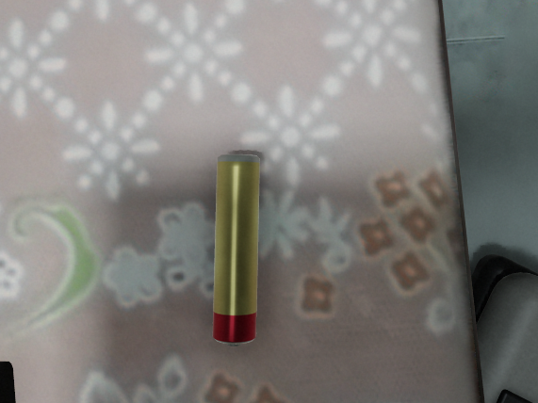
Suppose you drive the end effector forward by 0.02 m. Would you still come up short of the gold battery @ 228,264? Yes
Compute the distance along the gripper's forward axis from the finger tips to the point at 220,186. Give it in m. 0.046 m
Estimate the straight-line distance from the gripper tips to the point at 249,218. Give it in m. 0.048 m
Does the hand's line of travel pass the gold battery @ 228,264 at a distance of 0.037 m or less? Yes
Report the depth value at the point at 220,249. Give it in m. 0.135 m
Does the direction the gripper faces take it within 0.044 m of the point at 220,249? Yes
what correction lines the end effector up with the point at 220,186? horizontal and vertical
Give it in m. Left by 0.016 m and up by 0.025 m
